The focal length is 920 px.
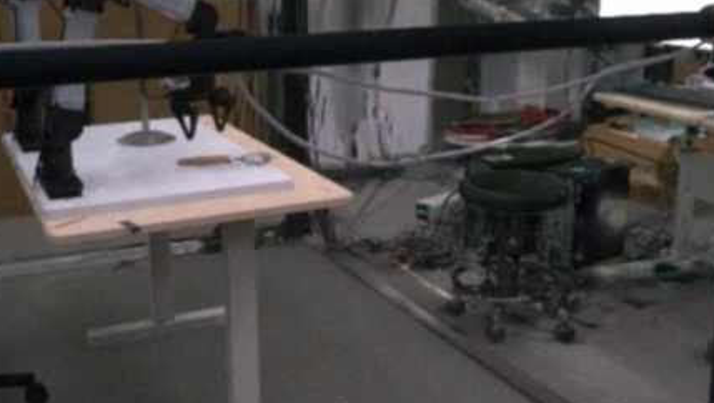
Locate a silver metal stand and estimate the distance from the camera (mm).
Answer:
[152,137], 2217 mm

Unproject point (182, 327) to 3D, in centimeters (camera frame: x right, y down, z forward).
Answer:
(-50.9, 36.6, 265.4)

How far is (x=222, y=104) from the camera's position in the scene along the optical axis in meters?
2.00

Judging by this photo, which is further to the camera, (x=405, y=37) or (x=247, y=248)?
(x=247, y=248)

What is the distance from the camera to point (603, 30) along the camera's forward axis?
4.196 feet

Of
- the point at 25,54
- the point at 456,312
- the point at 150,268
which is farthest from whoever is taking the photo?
the point at 456,312

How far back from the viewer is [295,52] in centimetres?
108.0

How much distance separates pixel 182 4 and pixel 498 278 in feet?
4.32

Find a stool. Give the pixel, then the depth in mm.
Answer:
(541, 190), 2553 mm

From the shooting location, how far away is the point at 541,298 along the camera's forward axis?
2.58 metres

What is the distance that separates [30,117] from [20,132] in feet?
0.15

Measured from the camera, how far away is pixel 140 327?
260.1 cm

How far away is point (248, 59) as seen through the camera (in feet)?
3.47

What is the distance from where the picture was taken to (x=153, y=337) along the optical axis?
2623mm

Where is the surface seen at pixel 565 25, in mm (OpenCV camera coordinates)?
(282, -238, 1253)

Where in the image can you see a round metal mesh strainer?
[223, 160]

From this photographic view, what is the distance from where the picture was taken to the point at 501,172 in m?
2.74

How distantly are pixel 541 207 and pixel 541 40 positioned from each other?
132.6 centimetres

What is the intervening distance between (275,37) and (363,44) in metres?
0.11

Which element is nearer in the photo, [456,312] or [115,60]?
[115,60]
